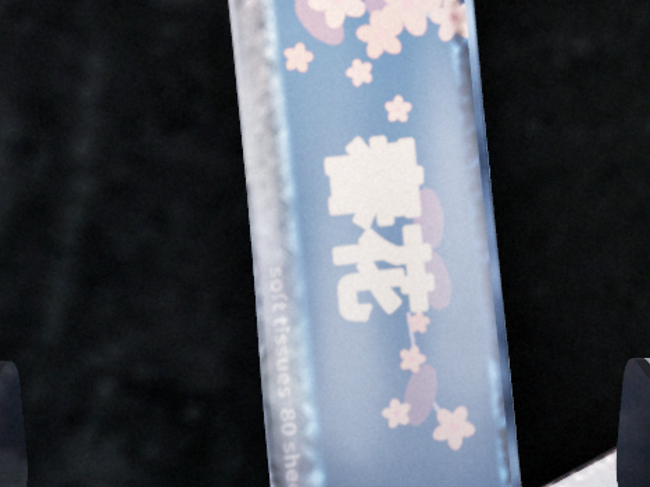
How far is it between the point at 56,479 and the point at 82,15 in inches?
4.23

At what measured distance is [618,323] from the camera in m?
0.236

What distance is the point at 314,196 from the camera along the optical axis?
7.94 inches

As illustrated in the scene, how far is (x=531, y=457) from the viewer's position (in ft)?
0.769

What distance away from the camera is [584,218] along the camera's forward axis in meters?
0.237

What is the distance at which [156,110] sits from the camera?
0.787ft

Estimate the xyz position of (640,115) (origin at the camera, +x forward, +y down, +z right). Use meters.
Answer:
(0.238, -0.030, 0.074)

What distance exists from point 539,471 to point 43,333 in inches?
4.67

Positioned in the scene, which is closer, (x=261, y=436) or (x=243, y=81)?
(x=243, y=81)

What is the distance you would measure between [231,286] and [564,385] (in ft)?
0.264

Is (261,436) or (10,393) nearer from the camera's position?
(10,393)

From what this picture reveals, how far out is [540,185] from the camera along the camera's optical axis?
23.8 centimetres

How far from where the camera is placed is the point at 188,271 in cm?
23.8

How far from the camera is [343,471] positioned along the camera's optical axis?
200 millimetres

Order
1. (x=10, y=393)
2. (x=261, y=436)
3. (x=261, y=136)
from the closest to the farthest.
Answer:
(x=10, y=393)
(x=261, y=136)
(x=261, y=436)

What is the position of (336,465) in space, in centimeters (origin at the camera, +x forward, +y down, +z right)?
(20.0, 4.3, 0.2)

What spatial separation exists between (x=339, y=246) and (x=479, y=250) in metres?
0.028
